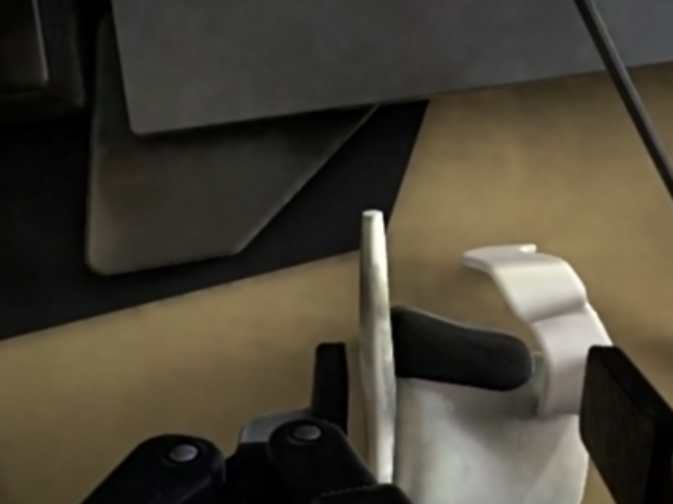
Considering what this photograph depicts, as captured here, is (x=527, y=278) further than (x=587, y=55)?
No

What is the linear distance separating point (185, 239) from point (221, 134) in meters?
0.057

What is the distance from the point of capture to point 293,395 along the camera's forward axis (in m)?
0.425

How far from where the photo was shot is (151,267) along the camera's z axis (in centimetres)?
40.7

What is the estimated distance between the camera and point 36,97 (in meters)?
0.365

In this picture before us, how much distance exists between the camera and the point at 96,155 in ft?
1.323

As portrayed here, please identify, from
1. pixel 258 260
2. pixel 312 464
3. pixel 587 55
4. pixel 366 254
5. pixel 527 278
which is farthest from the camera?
pixel 258 260

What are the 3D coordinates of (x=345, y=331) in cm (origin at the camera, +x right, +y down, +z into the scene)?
(0.5, 4.4, 42.4)

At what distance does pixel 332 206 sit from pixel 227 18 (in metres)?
0.110

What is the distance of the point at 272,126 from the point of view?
0.403 m

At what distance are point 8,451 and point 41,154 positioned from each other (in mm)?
166

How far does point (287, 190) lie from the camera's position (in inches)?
15.86

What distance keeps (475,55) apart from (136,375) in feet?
0.810

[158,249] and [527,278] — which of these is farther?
[158,249]

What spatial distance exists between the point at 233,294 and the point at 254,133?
8.9cm

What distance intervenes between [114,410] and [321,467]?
34.4 cm

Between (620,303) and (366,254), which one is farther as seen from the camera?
(620,303)

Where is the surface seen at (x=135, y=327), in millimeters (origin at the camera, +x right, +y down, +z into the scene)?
(-112, 42, 425)

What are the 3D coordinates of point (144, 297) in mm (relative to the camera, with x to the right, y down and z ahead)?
(-106, 25, 422)

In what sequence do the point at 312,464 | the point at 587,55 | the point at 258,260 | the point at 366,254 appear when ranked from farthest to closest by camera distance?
the point at 258,260 → the point at 587,55 → the point at 366,254 → the point at 312,464

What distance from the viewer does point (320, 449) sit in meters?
0.114

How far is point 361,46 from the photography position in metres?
0.388

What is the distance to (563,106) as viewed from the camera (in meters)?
0.422
